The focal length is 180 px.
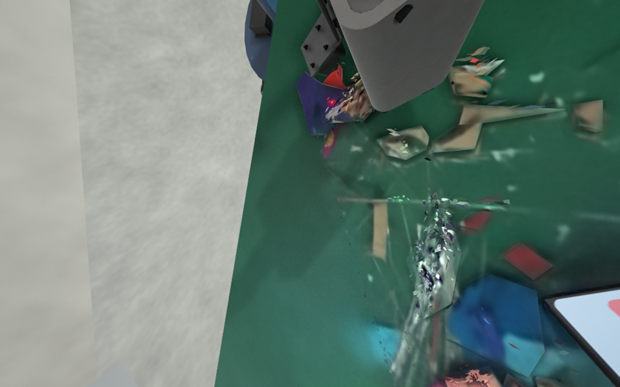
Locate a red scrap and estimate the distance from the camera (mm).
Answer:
(537, 265), 174 mm

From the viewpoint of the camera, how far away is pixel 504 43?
0.17m

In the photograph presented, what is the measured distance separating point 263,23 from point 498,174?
3.060 feet

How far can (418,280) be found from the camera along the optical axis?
21.9 cm

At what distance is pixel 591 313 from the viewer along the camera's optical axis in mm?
151

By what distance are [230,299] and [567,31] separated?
0.58 m

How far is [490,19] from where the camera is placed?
0.17m

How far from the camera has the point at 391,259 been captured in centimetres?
23.5

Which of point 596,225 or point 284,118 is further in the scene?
point 284,118

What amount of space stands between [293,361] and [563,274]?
0.39 metres

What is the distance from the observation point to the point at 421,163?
21.0cm

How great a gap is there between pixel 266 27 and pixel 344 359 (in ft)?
3.47

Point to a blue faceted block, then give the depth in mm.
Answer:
(516, 334), 184 mm

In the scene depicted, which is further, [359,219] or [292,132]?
[292,132]

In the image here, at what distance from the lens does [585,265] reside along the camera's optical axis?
16.3 cm

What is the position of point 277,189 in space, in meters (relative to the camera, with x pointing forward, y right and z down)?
(0.304, -0.055, -0.007)

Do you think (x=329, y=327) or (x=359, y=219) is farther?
(x=329, y=327)

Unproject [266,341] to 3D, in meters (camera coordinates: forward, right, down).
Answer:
(0.351, -0.085, 0.288)

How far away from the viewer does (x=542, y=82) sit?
163 millimetres
